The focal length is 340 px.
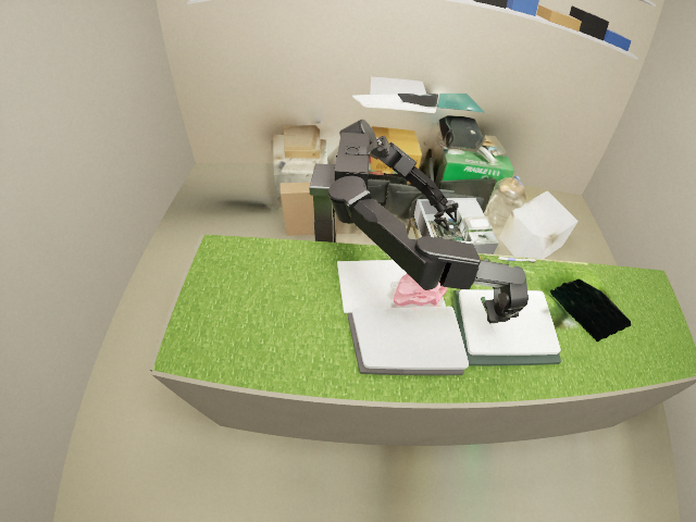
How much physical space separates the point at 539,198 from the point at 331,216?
183.6 centimetres

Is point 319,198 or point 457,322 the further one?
point 319,198

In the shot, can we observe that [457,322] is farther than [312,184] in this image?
No

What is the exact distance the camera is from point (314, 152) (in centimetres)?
235.0

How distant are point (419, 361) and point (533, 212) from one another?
5.832 ft

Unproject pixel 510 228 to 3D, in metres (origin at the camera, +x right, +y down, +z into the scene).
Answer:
(1.166, -0.230, 2.268)

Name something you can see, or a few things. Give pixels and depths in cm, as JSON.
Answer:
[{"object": "brown carton", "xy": [298, 139], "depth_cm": 240.8}, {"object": "black cloth", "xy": [578, 297], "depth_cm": 114.6}, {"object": "flat rectangular slab", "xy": [492, 360], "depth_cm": 100.0}, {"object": "water jar", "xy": [506, 191], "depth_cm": 218.7}, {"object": "white box", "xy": [529, 231], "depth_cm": 209.2}]

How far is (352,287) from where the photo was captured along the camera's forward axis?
1182mm

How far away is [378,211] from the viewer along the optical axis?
0.973 m

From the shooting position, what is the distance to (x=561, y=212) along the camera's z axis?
7.300 feet

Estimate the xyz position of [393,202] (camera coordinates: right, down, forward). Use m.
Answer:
(0.324, -0.417, 2.424)

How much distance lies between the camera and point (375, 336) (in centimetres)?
103.4

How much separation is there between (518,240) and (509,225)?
0.128 m

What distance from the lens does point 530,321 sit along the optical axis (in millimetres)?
1066

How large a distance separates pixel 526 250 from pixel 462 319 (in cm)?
143.0

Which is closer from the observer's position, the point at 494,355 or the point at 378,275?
the point at 494,355

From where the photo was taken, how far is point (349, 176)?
1086 millimetres

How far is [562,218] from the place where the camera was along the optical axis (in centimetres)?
218.7
